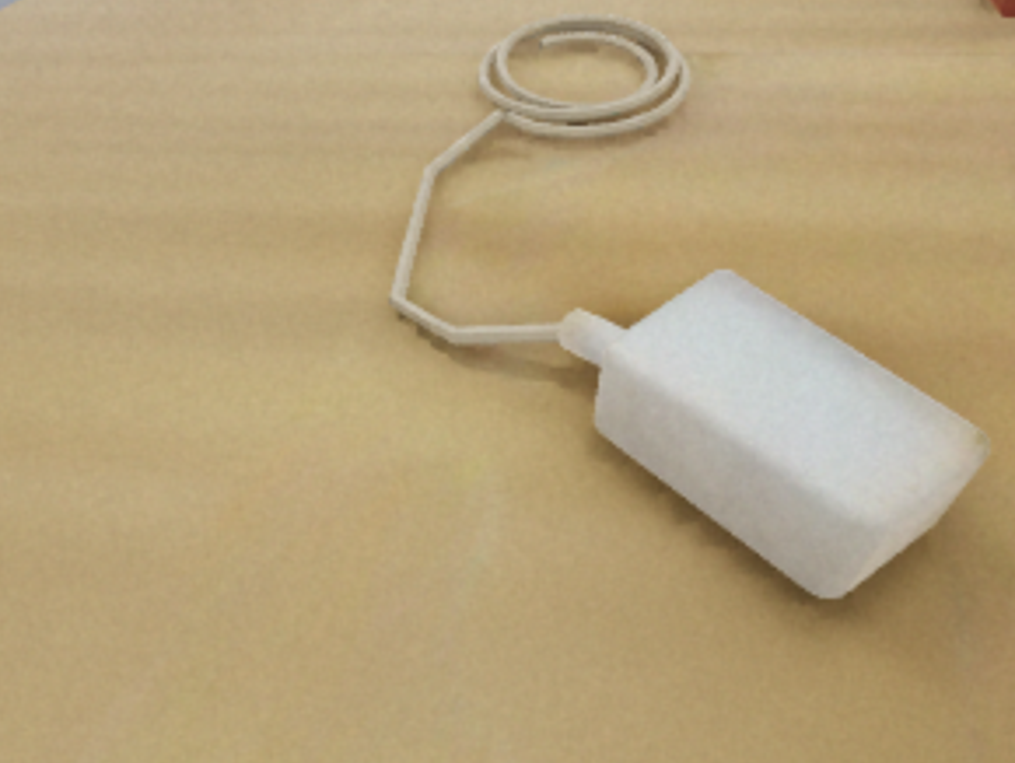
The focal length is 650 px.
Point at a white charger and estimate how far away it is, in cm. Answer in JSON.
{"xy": [726, 372], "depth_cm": 12.4}
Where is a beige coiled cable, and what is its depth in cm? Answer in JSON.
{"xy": [638, 29], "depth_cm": 29.2}
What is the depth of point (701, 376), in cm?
12.3
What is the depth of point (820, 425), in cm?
11.3
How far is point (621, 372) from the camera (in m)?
0.129
